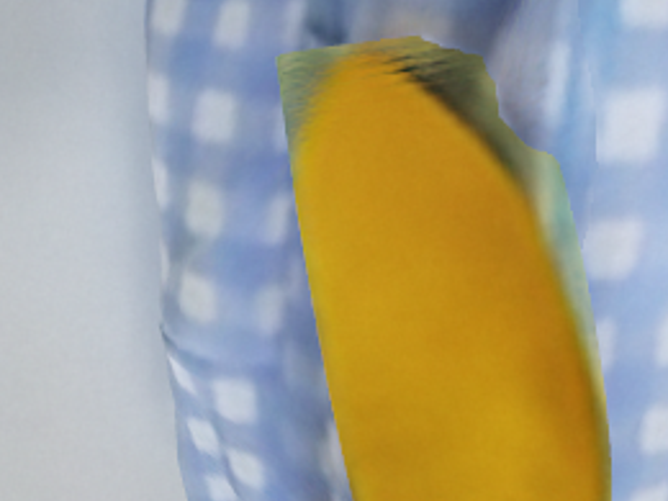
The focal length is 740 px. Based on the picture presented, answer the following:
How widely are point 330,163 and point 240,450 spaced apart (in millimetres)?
92

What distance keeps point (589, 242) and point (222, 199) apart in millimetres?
77

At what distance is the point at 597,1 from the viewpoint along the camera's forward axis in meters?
0.086

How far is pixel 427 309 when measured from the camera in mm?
92

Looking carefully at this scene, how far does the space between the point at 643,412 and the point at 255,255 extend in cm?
8.2

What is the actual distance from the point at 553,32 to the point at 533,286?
33mm

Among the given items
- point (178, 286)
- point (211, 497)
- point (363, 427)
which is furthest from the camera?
point (211, 497)

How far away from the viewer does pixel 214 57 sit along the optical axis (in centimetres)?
14.8

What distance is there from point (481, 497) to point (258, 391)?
0.271 ft

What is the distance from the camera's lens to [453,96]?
10.5 centimetres

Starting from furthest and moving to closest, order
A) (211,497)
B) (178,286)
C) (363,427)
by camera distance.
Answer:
1. (211,497)
2. (178,286)
3. (363,427)

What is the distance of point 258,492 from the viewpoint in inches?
6.88

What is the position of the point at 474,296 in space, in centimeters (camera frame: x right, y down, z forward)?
(1.7, 0.6, 9.2)

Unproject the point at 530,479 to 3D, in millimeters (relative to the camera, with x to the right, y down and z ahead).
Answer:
(24, 29, 87)

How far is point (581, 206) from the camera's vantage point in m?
0.101

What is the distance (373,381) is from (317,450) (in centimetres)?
7.5

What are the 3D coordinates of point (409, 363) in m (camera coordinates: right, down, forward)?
(0.009, 0.014, 0.090)

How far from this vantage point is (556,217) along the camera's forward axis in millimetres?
93

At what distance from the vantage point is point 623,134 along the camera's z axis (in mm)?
95

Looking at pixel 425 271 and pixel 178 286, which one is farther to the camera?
pixel 178 286

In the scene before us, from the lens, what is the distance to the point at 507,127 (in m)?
0.100

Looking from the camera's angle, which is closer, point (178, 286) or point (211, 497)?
point (178, 286)
